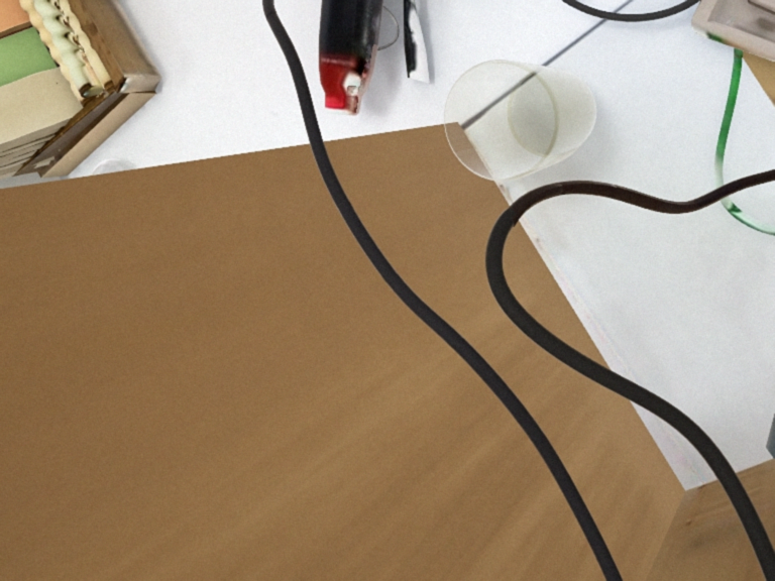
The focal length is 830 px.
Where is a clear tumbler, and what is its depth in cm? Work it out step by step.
Location: (504, 120)
Endpoints: (444, 110), (590, 135)
Size in the image = √((590 - 444)² + (135 - 110)²) = 148 px
Real size ≈ 10.0 cm
Distance = focal length · real size / size in the image = 830 · 10.0 / 148 = 56.1 cm
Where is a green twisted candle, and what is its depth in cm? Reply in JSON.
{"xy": [75, 55], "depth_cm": 71.5}
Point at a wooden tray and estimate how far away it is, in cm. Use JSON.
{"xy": [122, 70], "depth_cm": 70.6}
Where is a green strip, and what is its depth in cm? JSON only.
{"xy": [736, 72], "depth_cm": 51.4}
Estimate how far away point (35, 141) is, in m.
0.74
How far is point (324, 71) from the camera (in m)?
0.59
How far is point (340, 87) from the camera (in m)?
0.59
